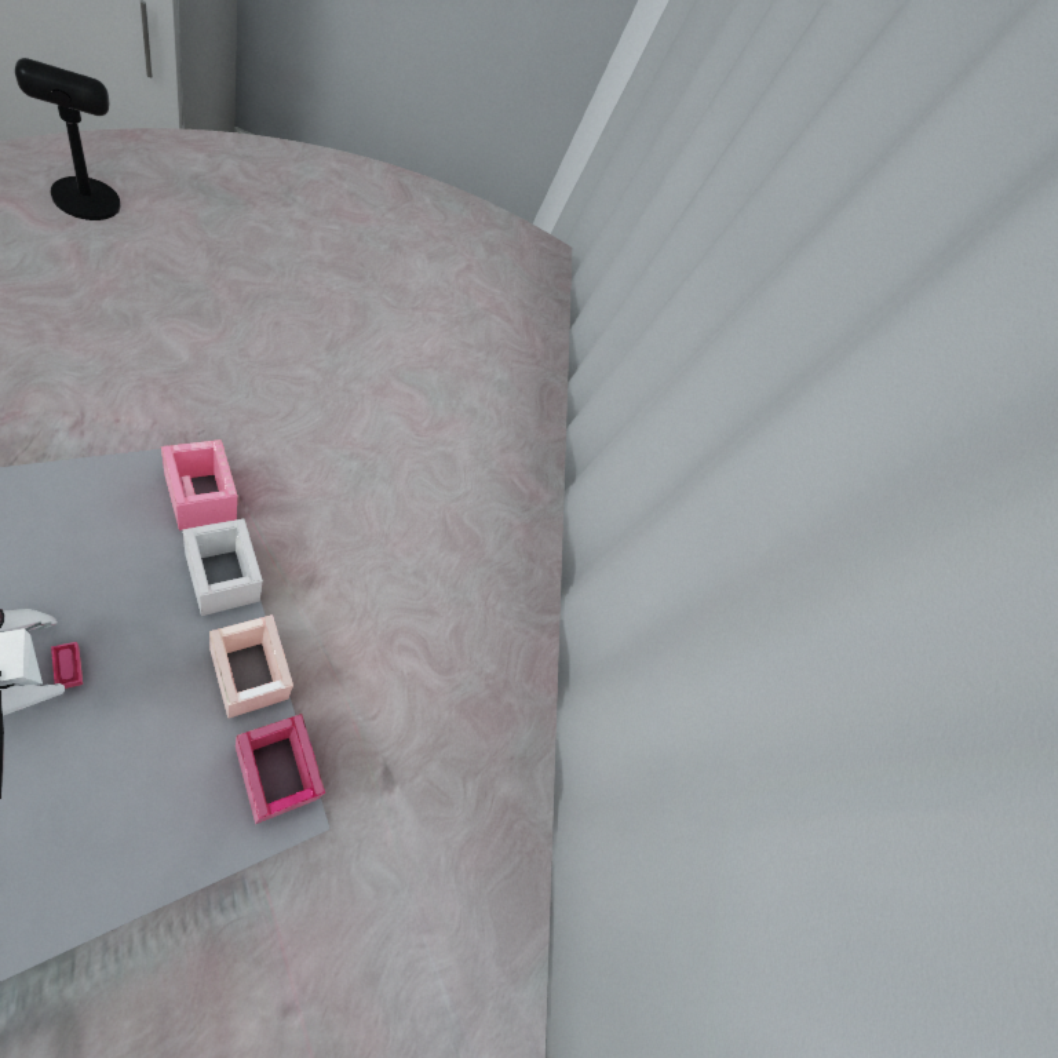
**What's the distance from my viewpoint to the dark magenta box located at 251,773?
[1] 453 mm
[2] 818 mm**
1

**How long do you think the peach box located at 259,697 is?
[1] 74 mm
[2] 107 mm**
1

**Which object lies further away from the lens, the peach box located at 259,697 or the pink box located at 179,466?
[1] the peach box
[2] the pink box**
2

